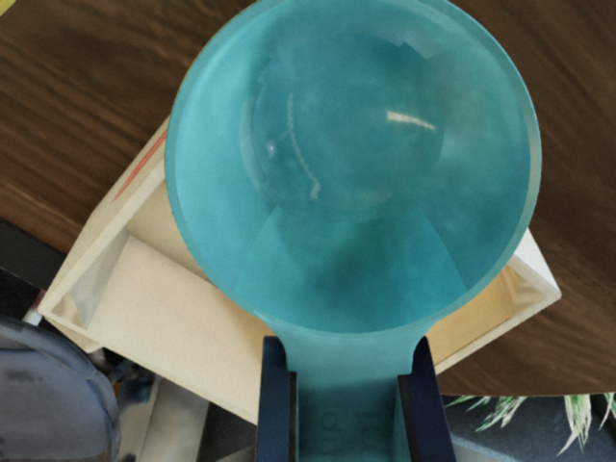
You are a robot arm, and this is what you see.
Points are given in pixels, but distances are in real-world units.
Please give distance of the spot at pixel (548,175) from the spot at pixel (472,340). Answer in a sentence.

The distance separating the spot at pixel (548,175) and the spot at pixel (472,340) is roughly 8.0 cm.

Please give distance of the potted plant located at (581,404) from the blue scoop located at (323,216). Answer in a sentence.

The distance separating the potted plant located at (581,404) and the blue scoop located at (323,216) is roughly 88.8 cm.

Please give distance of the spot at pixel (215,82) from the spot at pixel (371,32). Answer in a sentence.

The distance separating the spot at pixel (215,82) and the spot at pixel (371,32) is roughly 3.3 cm.

